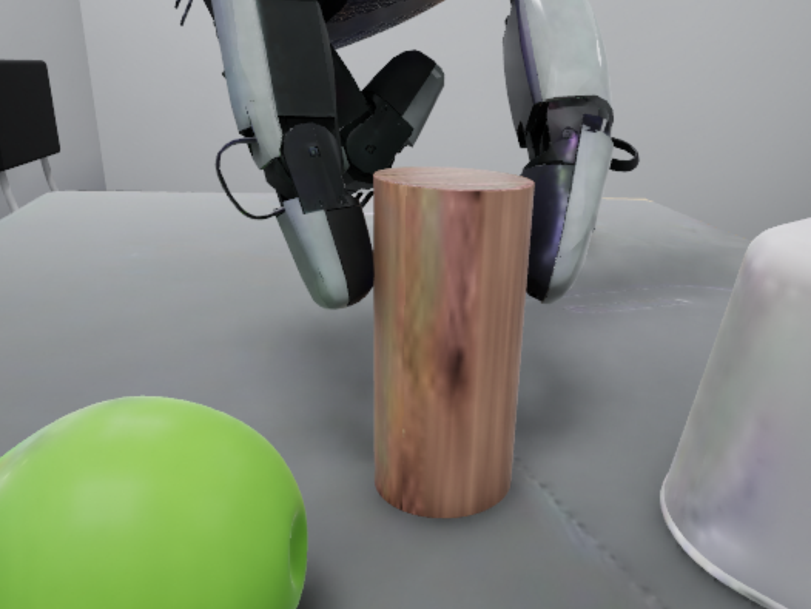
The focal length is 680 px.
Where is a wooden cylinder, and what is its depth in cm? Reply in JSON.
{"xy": [463, 276], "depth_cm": 17.9}
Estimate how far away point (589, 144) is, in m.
0.204
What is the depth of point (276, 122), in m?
0.176
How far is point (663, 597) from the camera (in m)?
0.179
